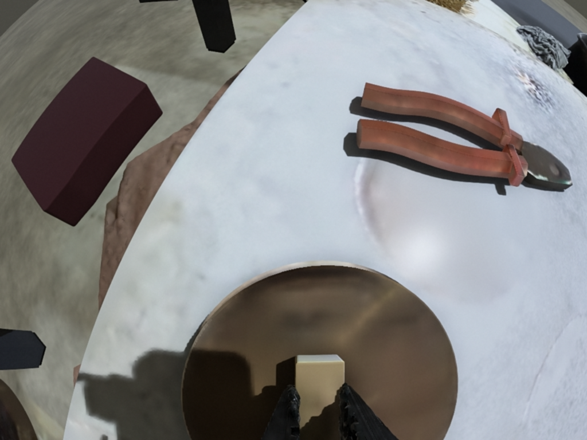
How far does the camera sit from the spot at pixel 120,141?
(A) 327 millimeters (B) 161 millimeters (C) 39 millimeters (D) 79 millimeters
A
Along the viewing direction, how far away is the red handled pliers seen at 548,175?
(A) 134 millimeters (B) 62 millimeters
A
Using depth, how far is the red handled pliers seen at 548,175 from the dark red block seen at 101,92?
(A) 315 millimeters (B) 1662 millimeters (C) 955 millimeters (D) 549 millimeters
D
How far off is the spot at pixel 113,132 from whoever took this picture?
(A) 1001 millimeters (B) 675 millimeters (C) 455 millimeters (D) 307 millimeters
D
